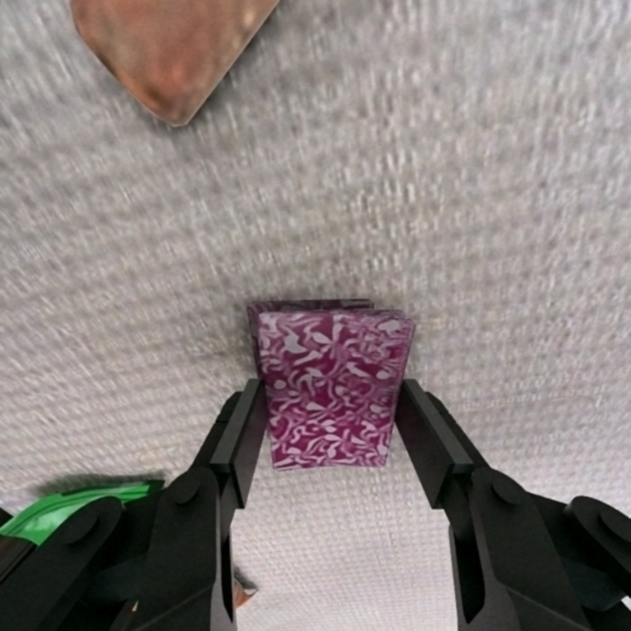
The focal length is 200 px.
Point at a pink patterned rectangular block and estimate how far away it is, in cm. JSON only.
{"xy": [338, 377], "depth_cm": 8.8}
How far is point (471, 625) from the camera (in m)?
0.041
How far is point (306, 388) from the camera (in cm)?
9.0
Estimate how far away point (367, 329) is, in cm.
7.7
